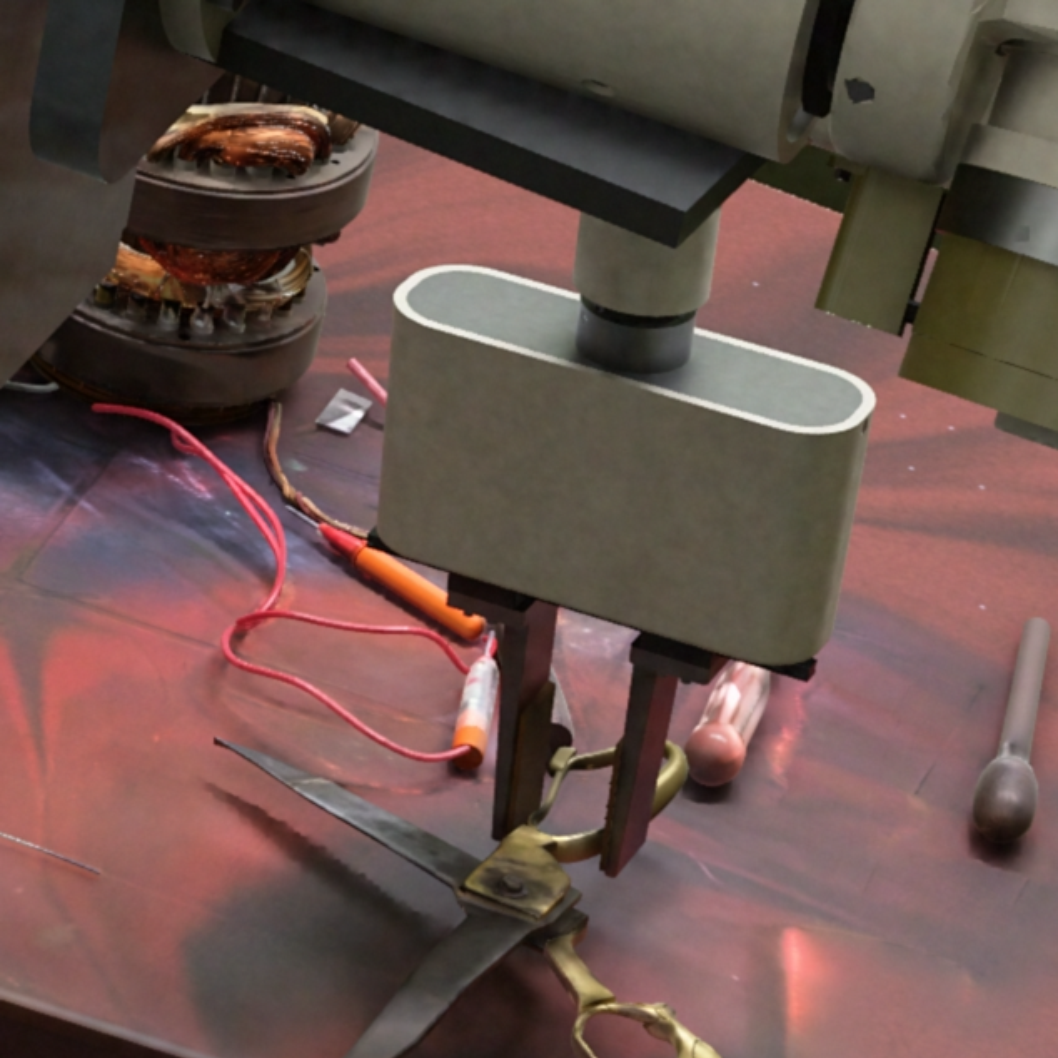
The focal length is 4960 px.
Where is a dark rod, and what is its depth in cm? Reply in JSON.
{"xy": [1007, 823], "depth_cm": 169.2}
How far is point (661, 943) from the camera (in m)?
1.613
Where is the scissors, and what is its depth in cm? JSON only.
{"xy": [504, 903], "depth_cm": 155.1}
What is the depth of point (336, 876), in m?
1.604
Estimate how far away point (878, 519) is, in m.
1.874
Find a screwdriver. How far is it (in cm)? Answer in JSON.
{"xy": [735, 706], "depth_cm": 170.8}
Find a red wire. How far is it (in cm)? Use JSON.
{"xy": [312, 691], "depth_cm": 164.7}
